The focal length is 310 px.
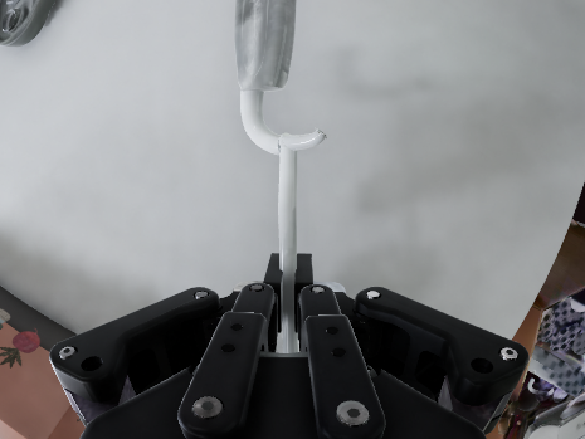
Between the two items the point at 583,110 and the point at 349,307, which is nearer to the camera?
the point at 349,307

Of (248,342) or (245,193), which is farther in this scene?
(245,193)

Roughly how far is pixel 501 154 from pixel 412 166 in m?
0.07

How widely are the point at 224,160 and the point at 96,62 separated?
12.6 centimetres

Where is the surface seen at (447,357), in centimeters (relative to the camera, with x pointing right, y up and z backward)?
(4.1, -3.6, -6.8)

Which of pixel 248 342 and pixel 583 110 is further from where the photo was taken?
pixel 583 110

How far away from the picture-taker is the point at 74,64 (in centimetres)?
16.7

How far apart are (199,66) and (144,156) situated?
7.0 centimetres

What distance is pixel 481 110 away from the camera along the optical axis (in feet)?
0.57

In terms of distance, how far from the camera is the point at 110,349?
0.208ft

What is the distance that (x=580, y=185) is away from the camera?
186mm

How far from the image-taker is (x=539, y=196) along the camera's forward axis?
19.0 centimetres

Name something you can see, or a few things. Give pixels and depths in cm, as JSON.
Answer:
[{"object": "grey brush", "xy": [258, 54], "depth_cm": 11.1}]

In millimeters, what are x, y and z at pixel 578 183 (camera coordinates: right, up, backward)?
(253, 33, -186)

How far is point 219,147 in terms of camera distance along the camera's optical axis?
0.18 meters

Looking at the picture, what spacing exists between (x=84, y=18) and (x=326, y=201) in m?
0.23

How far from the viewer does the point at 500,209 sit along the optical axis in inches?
7.58

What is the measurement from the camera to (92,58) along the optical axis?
6.56 inches
